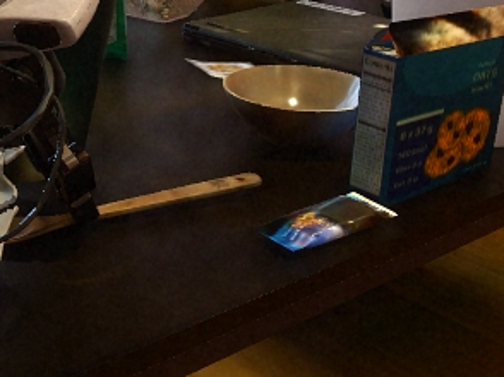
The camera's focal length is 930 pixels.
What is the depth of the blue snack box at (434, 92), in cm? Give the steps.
True size ≈ 17.0 cm
Edge pixels: (423, 191), (443, 14)
Apparent size = sqrt((443 - 423)^2 + (191 - 14)^2) = 178 px
Distance = focal length * true size / apparent size = 930 * 17.0 / 178 = 88.8 cm
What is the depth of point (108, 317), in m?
0.68
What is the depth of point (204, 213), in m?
0.84
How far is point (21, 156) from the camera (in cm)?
86.7
